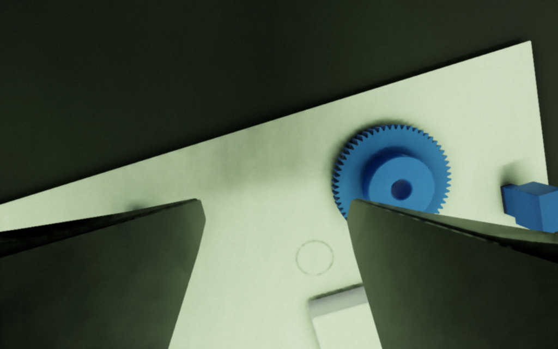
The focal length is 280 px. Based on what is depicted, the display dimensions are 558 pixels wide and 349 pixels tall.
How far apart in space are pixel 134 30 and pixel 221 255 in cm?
13.2

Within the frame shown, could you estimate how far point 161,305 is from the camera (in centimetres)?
7.0

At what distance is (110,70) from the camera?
0.152 metres

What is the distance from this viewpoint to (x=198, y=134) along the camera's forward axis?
0.522ft

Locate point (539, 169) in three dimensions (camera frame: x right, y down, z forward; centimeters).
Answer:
(14.8, -0.3, 16.0)

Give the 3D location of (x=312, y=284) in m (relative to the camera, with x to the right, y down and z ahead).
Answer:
(0.020, 0.066, 0.170)

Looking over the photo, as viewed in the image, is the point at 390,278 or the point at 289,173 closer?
the point at 390,278

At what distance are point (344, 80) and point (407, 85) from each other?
0.033 metres

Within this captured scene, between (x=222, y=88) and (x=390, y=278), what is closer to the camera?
(x=390, y=278)

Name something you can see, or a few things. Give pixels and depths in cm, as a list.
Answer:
- blue gear wheel (391, 152): 14.6 cm

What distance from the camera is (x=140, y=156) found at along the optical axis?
161 mm

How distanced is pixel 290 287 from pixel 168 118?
0.122m

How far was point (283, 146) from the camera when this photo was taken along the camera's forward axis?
0.507 ft

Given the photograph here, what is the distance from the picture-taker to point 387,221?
68 millimetres

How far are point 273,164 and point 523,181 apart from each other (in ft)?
0.469

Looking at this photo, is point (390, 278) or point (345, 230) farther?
point (345, 230)

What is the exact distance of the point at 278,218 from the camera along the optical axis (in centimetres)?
16.2

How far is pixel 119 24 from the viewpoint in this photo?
0.484ft
